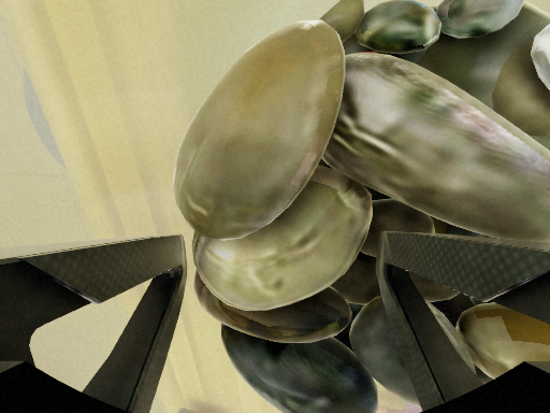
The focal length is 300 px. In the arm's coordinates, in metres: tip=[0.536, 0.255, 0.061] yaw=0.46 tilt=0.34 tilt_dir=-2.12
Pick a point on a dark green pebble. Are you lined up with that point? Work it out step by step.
Dark green pebble: pixel (380, 34)
Spot straight below the gripper: (296, 229)
Error right in the picture ~ 0.020 m
Error up in the picture ~ 0.060 m
Picture right, in the arm's axes = (cos(yaw), sin(yaw)) = (cos(0.46), sin(0.46)) = (0.896, 0.444)
Picture up, in the arm's axes = (-sin(yaw), cos(yaw)) = (-0.444, 0.896)
Move = error right * picture right + error up * picture up = 0.020 * (0.896, 0.444) + 0.060 * (-0.444, 0.896) = (-0.009, 0.063) m
Target = tip + move = (0.536, 0.255) + (-0.009, 0.063) = (0.527, 0.318) m
Distance to move = sqrt((-0.009)**2 + 0.063**2) = 0.064 m
Lined up (within 0.02 m)? 0.064 >= 0.02, so no
